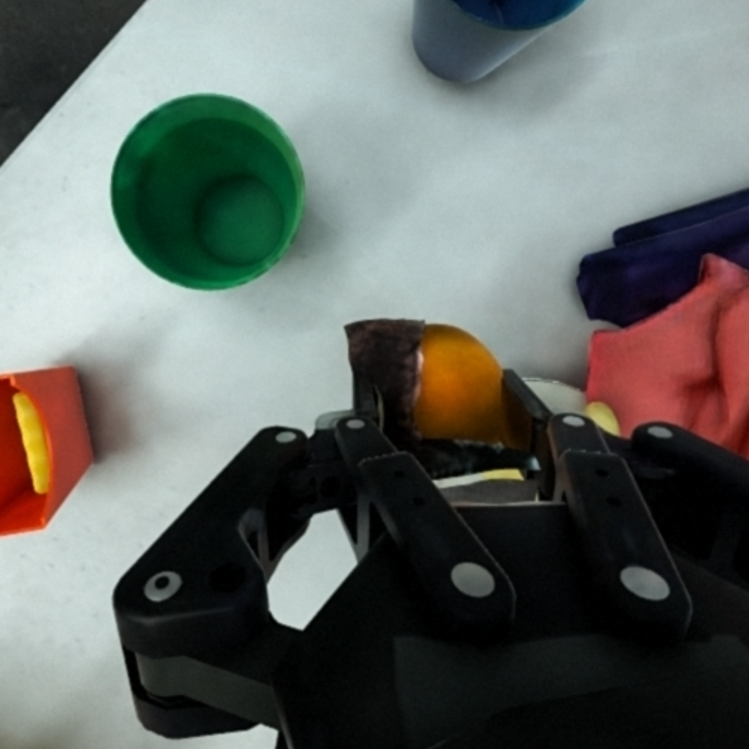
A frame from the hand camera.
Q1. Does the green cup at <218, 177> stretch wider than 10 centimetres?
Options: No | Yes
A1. No

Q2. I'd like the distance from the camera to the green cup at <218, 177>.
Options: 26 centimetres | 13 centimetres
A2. 26 centimetres

